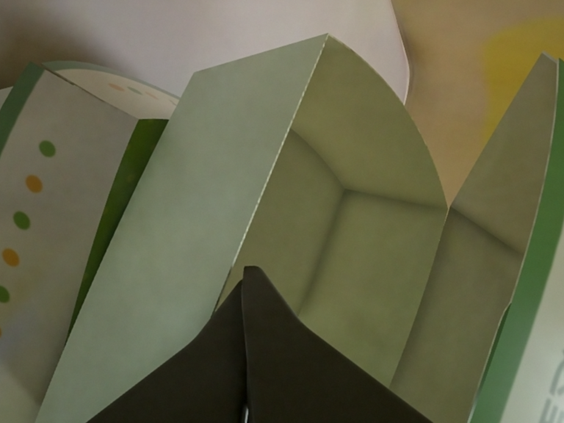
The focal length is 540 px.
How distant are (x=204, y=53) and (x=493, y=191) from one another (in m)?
0.150

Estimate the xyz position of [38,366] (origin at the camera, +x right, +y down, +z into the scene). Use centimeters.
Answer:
(-5.9, 3.8, 12.9)

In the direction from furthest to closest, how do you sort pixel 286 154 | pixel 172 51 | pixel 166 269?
pixel 172 51
pixel 286 154
pixel 166 269

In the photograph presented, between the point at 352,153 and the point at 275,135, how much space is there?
0.084 metres

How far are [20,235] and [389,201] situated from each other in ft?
0.426

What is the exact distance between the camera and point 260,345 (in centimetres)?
6.1

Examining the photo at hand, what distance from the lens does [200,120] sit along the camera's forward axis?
0.124 m

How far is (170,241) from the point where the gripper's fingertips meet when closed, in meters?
0.021

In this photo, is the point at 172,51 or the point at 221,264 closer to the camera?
the point at 221,264

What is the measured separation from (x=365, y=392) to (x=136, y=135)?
0.317ft

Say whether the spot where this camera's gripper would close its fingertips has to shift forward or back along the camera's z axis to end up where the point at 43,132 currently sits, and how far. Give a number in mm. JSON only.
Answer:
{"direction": "forward", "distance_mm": 26}

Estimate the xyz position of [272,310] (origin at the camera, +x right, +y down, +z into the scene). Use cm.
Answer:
(-0.1, 1.3, 7.3)

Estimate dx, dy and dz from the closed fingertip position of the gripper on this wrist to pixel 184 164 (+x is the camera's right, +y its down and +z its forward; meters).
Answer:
(-0.016, -0.028, 0.014)

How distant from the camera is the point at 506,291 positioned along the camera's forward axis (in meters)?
0.190

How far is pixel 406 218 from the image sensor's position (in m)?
0.203

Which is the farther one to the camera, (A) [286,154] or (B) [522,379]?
(A) [286,154]

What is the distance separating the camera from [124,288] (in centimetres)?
11.6

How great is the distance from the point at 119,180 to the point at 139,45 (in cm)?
11.1

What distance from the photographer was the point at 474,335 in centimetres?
19.0

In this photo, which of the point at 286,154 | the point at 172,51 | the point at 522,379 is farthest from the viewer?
the point at 172,51

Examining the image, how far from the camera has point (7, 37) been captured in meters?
0.169

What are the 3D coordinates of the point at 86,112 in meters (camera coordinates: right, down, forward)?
(-0.048, -0.024, 0.131)

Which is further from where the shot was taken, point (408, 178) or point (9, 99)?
point (408, 178)

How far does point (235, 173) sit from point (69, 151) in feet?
0.162

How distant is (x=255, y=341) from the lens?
6.2 centimetres

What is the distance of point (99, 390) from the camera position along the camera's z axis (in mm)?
109

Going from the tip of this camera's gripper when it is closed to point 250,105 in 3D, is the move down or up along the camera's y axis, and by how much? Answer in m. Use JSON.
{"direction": "up", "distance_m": 0.040}
